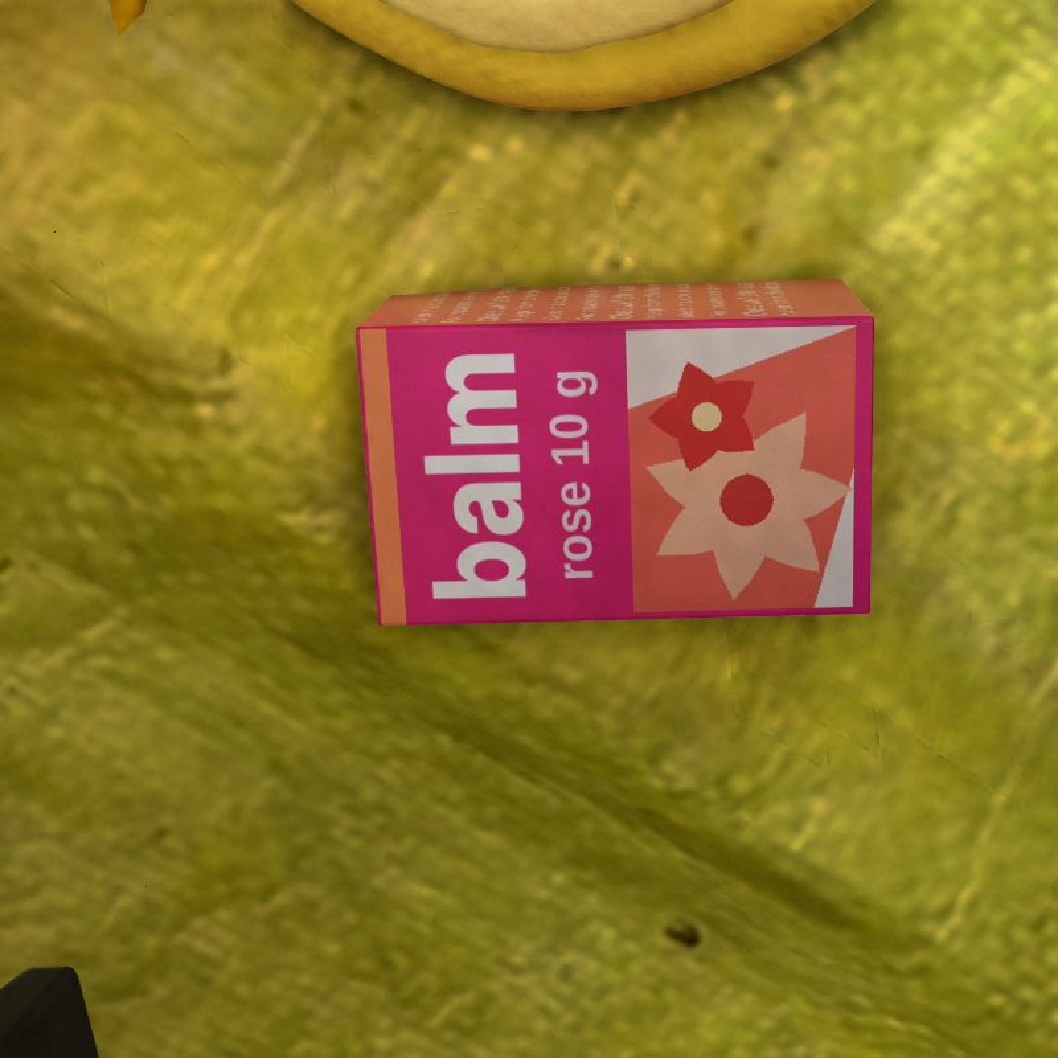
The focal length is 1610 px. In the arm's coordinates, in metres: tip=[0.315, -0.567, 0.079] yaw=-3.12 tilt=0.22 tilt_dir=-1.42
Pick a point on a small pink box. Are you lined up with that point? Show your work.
Small pink box: pixel (571, 487)
Going straight down, the gripper lands at: (642, 582)
Gap right in the image ≈ -0.007 m
Gap up in the image ≈ 0.018 m
Image right, in the arm's axes = (cos(yaw), sin(yaw)) = (cos(-3.12), sin(-3.12)) = (-1.000, -0.022)
Image up, in the arm's axes = (-sin(yaw), cos(yaw)) = (0.022, -1.000)
Move = gap right × image right + gap up × image up = -0.007 × (-1.000, -0.022) + 0.018 × (0.022, -1.000) = (0.007, -0.018) m
New position = tip + move = (0.315, -0.567) + (0.007, -0.018) = (0.322, -0.585) m
Length of the move = √(0.007² + (-0.018)²) = 0.019 m
Lined up (within 0.02 m)? 0.019 < 0.02, so yes
